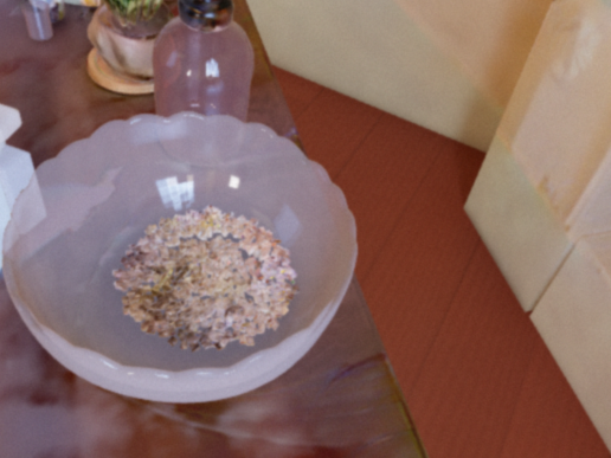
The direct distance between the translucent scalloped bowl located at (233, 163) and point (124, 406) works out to 17.5 cm.
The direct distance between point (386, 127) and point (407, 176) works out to 19.6 cm.
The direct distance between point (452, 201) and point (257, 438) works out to 125.9 cm.
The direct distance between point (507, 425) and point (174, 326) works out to 93.9 cm.
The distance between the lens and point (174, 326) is 39.6 cm.
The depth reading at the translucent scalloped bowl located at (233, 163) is 44.8 cm.
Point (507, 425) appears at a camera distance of 115.5 cm.
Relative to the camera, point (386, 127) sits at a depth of 171.5 cm.
